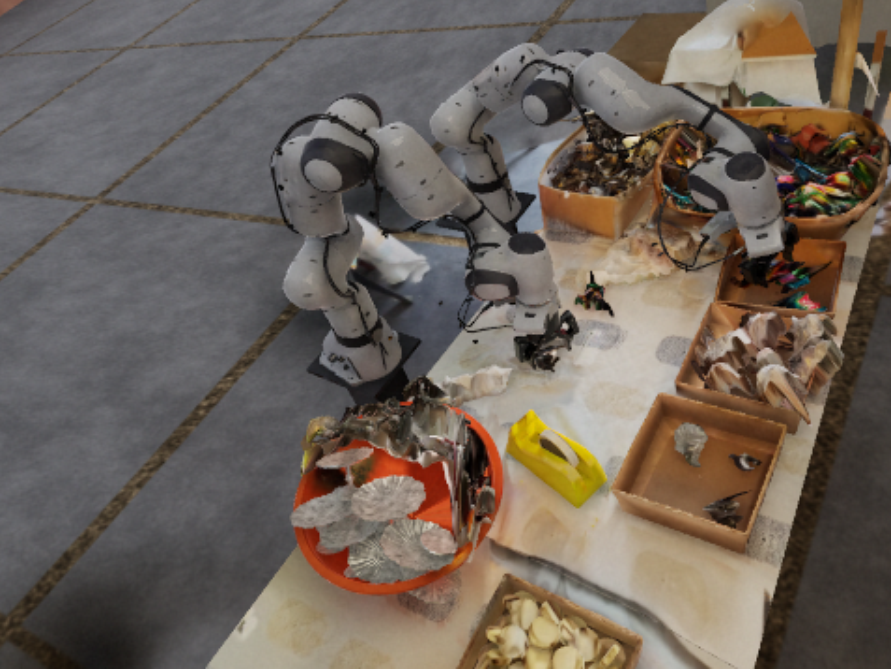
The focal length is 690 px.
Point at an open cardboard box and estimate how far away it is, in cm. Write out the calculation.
Pixel: (650, 488)
Edge pixels: (633, 442), (767, 491)
Span in pixels = √((767 − 633)² + (491 − 442)²) = 143 px
Physical span ≈ 24.3 cm
Distance = focal length × physical span / span in pixels = 690 × 24.3 / 143 = 117.3 cm
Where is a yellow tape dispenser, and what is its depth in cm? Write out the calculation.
Pixel: (561, 468)
Edge pixels: (513, 424), (597, 491)
Span in pixels = √((597 − 513)² + (491 − 424)²) = 107 px
Physical span ≈ 20.3 cm
Distance = focal length × physical span / span in pixels = 690 × 20.3 / 107 = 130.9 cm
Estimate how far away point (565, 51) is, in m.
1.54
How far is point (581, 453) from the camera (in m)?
1.29
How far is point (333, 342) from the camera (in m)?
1.68
